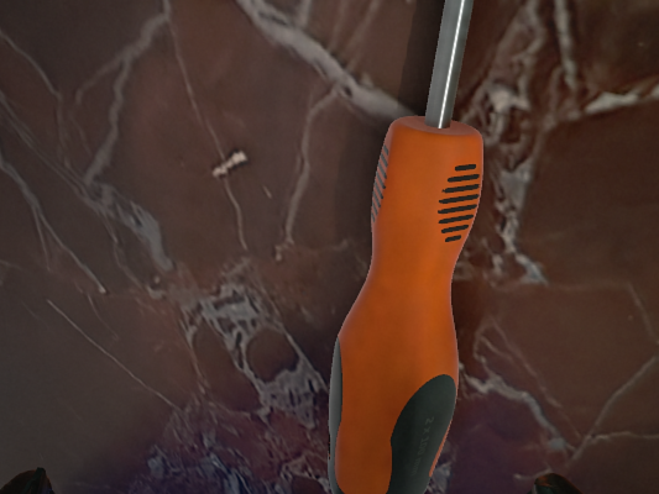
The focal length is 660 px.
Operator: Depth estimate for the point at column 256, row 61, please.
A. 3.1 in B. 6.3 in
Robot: B
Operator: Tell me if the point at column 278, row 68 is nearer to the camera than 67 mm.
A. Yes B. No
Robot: B
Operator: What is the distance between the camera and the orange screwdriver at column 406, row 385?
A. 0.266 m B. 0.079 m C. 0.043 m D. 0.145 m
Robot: D
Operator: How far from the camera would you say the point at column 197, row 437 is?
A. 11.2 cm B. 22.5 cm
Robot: B
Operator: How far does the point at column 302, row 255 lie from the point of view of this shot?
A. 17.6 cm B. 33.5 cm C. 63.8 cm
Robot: A
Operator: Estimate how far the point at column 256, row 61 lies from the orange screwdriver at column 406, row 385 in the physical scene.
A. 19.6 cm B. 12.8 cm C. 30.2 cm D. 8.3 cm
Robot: D
